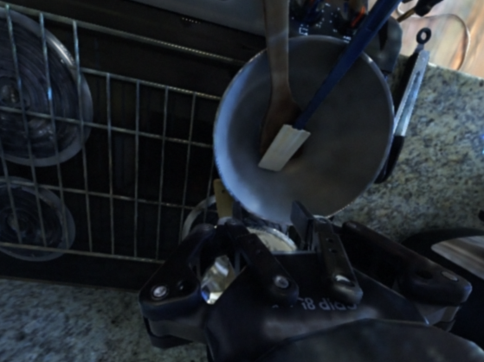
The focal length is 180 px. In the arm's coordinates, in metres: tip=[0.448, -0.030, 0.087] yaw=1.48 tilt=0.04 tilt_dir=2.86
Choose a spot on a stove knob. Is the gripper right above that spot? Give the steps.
Stove knob: at (310, 8)
Spot straight below the gripper: (251, 176)
Offset right in the picture ≈ 0.087 m
Offset up in the picture ≈ 0.253 m
Picture right, in the arm's axes = (cos(yaw), sin(yaw)) = (cos(1.48), sin(1.48)) = (0.091, 0.996)
Picture up, in the arm's axes = (-sin(yaw), cos(yaw)) = (-0.996, 0.091)
Move = offset right · picture right + offset up · picture up = 0.087 · (0.091, 0.996) + 0.253 · (-0.996, 0.091) = (-0.244, 0.110) m
New position = tip + move = (0.448, -0.030) + (-0.244, 0.110) = (0.204, 0.080) m
Length of the move = √((-0.244)² + 0.110²) = 0.268 m
Lined up (within 0.02 m)? 0.268 ≥ 0.02, so no
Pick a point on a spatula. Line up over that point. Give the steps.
Spatula: at (295, 136)
Spot straight below the gripper: (251, 176)
Offset right in the picture ≈ 0.056 m
Offset up in the picture ≈ 0.066 m
Picture right, in the arm's axes = (cos(yaw), sin(yaw)) = (cos(1.48), sin(1.48)) = (0.091, 0.996)
Picture up, in the arm's axes = (-sin(yaw), cos(yaw)) = (-0.996, 0.091)
Move = offset right · picture right + offset up · picture up = 0.056 · (0.091, 0.996) + 0.066 · (-0.996, 0.091) = (-0.061, 0.062) m
New position = tip + move = (0.448, -0.030) + (-0.061, 0.062) = (0.387, 0.032) m
Length of the move = √((-0.061)² + 0.062²) = 0.087 m
Lined up already (within 0.02 m)? 0.087 ≥ 0.02, so no
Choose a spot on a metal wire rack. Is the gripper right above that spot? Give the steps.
Metal wire rack: at (164, 44)
Spot straight below the gripper: (251, 176)
Offset right in the picture ≈ -0.131 m
Offset up in the picture ≈ 0.193 m
Picture right, in the arm's axes = (cos(yaw), sin(yaw)) = (cos(1.48), sin(1.48)) = (0.091, 0.996)
Picture up, in the arm's axes = (-sin(yaw), cos(yaw)) = (-0.996, 0.091)
Move = offset right · picture right + offset up · picture up = -0.131 · (0.091, 0.996) + 0.193 · (-0.996, 0.091) = (-0.204, -0.113) m
New position = tip + move = (0.448, -0.030) + (-0.204, -0.113) = (0.244, -0.143) m
Length of the move = √((-0.204)² + (-0.113)²) = 0.233 m
Lined up (within 0.02 m)? 0.233 ≥ 0.02, so no
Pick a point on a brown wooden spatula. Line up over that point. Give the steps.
Brown wooden spatula: at (273, 10)
Spot straight below the gripper: (251, 176)
Offset right in the picture ≈ -0.001 m
Offset up in the picture ≈ 0.159 m
Picture right, in the arm's axes = (cos(yaw), sin(yaw)) = (cos(1.48), sin(1.48)) = (0.091, 0.996)
Picture up, in the arm's axes = (-sin(yaw), cos(yaw)) = (-0.996, 0.091)
Move = offset right · picture right + offset up · picture up = -0.001 · (0.091, 0.996) + 0.159 · (-0.996, 0.091) = (-0.158, 0.013) m
New position = tip + move = (0.448, -0.030) + (-0.158, 0.013) = (0.290, -0.017) m
Length of the move = √((-0.158)² + 0.013²) = 0.159 m
Lined up already (within 0.02 m)? 0.159 ≥ 0.02, so no
